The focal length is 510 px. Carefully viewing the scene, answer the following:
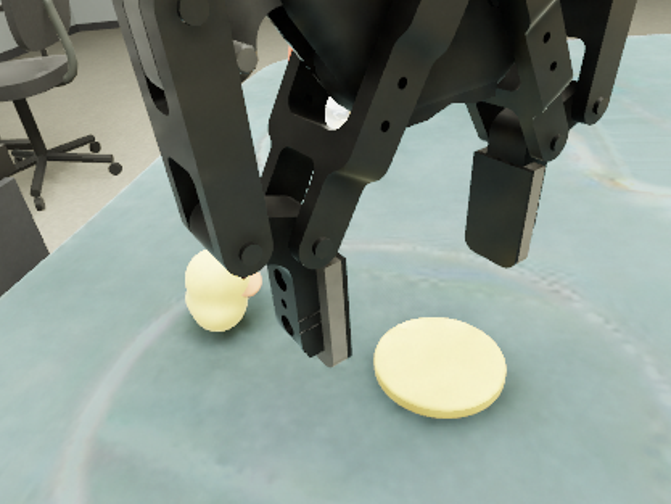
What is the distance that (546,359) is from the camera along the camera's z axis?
205 millimetres

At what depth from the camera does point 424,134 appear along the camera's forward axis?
1.326 ft

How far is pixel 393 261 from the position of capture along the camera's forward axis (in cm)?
26.7

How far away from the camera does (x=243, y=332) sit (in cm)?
22.9

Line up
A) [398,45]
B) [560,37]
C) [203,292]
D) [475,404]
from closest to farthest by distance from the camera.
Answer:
[398,45] < [560,37] < [475,404] < [203,292]

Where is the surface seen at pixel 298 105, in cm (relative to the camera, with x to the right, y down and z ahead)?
(-0.9, -3.6, 12.7)

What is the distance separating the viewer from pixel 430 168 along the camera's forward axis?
35.4 cm

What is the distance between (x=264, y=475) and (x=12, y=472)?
0.093 m

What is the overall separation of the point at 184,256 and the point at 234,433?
0.129 metres

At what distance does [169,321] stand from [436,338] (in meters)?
0.123

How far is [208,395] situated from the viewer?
0.653 feet

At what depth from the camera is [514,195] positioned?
0.168m

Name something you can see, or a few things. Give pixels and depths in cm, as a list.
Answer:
- flat yellow disc (462, 384): 18.9 cm

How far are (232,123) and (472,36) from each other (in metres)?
0.063

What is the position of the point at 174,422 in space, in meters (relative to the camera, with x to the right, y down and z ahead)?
(-0.062, 0.065, 0.189)

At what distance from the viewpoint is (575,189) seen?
31.5 centimetres

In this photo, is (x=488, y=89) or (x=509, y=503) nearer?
(x=488, y=89)

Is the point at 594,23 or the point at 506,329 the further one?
the point at 506,329
